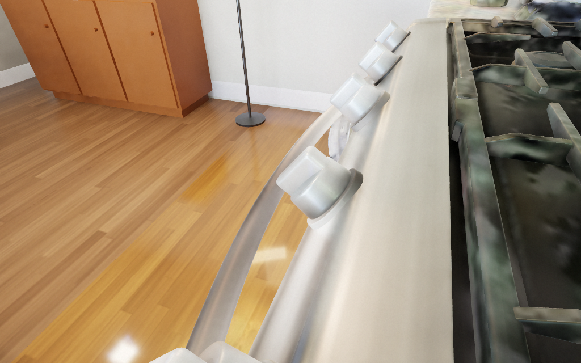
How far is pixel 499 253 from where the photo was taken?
14.8 cm

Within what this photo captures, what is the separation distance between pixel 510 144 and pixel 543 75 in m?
0.162

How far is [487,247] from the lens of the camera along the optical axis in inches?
5.91

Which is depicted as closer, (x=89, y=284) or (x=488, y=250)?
(x=488, y=250)

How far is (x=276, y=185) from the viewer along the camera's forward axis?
360mm

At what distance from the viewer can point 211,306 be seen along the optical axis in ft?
0.772

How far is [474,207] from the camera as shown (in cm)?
17.4

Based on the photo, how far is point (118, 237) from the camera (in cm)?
144.9

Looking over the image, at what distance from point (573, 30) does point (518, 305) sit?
0.588 m

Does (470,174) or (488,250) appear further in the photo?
(470,174)

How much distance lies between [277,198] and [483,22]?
1.589ft

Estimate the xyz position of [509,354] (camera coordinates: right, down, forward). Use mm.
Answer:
(76, 60, 112)

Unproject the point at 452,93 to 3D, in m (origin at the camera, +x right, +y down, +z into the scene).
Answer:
(0.159, -0.087, 0.319)

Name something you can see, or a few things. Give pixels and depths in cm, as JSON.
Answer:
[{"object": "oven door handle", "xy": [226, 302], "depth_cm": 24.1}, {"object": "stove grate", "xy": [535, 81], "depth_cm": 29.2}, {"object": "stove knob", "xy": [387, 36], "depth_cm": 53.1}]

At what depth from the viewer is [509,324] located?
12.1 cm

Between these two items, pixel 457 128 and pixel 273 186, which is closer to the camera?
pixel 457 128

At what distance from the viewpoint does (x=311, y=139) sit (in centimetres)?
44.9

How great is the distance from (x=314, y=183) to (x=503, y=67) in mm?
267
